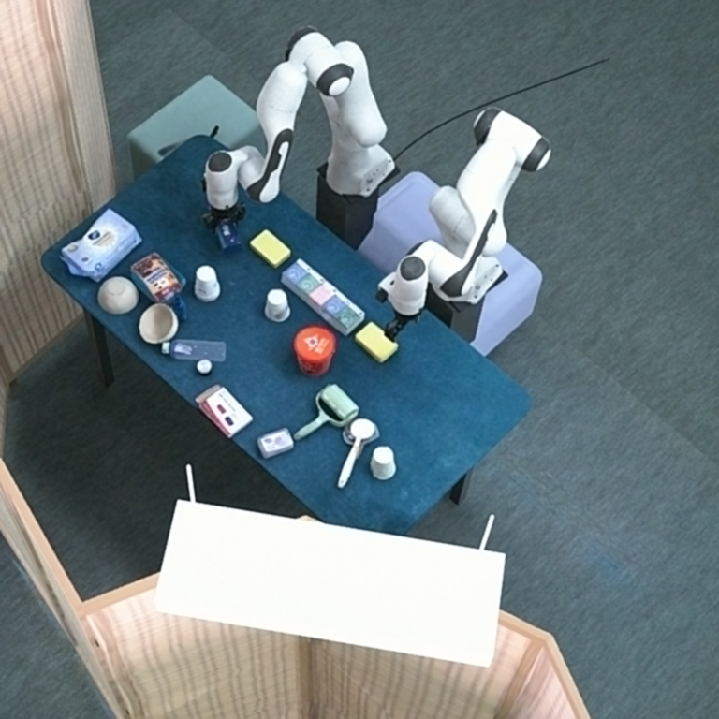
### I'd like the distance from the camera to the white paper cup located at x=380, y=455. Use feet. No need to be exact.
14 feet.

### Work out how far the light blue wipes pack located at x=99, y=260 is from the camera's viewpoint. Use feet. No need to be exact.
15 feet.

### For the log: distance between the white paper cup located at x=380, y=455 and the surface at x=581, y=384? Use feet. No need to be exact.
4 feet.

